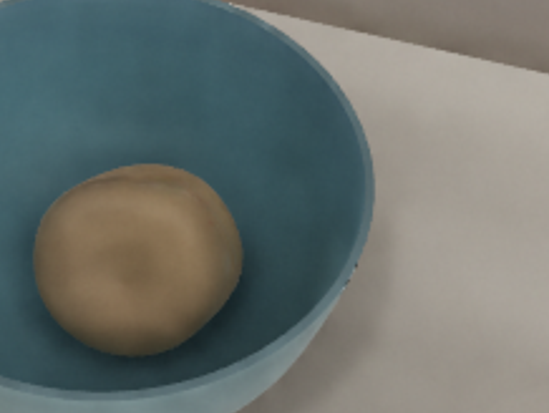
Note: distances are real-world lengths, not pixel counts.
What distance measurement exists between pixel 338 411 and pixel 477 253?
0.258 ft

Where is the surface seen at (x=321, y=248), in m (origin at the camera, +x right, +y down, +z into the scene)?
(0.014, 0.013, 0.501)

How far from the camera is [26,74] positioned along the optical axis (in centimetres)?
52.0

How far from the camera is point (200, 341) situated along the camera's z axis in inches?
20.22

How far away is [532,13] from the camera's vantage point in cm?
61.4

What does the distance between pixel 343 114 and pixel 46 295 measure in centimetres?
10.4

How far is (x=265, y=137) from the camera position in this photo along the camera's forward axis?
52.3 cm

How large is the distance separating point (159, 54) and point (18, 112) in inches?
1.95

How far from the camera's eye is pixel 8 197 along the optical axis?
53.0 cm

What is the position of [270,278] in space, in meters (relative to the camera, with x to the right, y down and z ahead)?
(-0.001, 0.023, 0.517)

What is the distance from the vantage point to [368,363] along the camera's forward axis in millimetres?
520

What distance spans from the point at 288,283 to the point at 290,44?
74mm

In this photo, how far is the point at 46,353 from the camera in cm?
50.8

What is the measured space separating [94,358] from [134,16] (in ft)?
0.355

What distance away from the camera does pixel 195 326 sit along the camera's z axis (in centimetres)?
49.1

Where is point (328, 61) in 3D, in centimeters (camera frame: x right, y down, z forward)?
(2.0, -5.3, 59.7)

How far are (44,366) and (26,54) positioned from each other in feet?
0.322

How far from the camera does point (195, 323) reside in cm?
49.0
